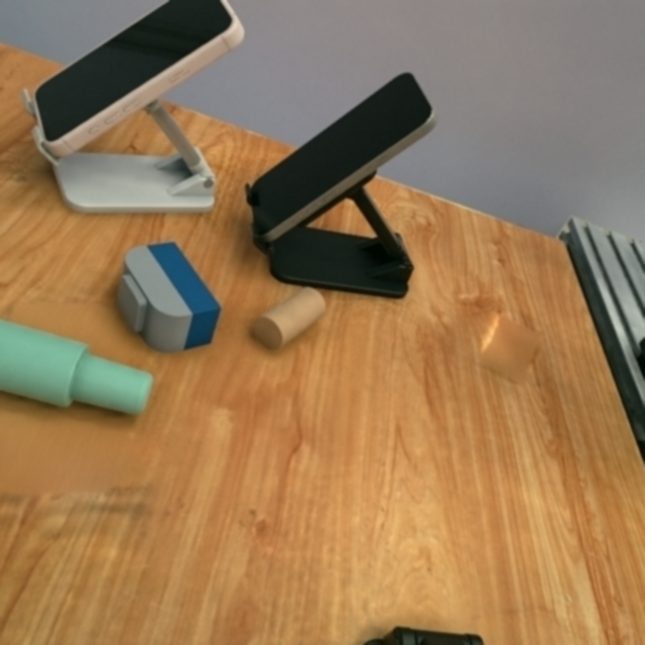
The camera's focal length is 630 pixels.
(1) Not the pixel distance, the real one: how far is the pink edged phone at pixel <180, 28> from the mint green tube at pixel <67, 362>? Answer in a sentence.
Solution: As the crow flies, the pink edged phone at pixel <180, 28> to the mint green tube at pixel <67, 362> is 9 inches.
(2) Not the pixel distance, the real one: how far is the black phone stand at pixel <291, 259> from the white phone stand at pixel <106, 194>? Answer in a sentence.
Solution: As the crow flies, the black phone stand at pixel <291, 259> to the white phone stand at pixel <106, 194> is 6 inches.
(3) Not the pixel distance, the real one: how far is the small wooden cylinder at pixel <291, 320> from the point at <133, 452>? Answer in a sentence.
Solution: As the crow flies, the small wooden cylinder at pixel <291, 320> to the point at <133, 452> is 5 inches.
(4) Not the pixel distance, the real one: how far is the point at <142, 116> from the point at <172, 555>? Answer in a sentence.
Solution: As the crow flies, the point at <142, 116> to the point at <172, 555> is 16 inches.
(5) Not the pixel distance, the real one: how far is the point at <510, 617> from the point at <345, 387>? Answer in a sentence.
Solution: As the crow flies, the point at <510, 617> to the point at <345, 387> is 6 inches.
(6) Not the pixel distance, the real one: how far is the point at <545, 240> from the point at <45, 347>? Answer in a sentence.
Solution: As the crow flies, the point at <545, 240> to the point at <45, 347> is 20 inches.
(7) If I'm looking through this camera, how far away is the small wooden cylinder at pixel <291, 320>? Answer in a sentence.
Solution: From where the picture was taken, the small wooden cylinder at pixel <291, 320> is about 16 inches away.
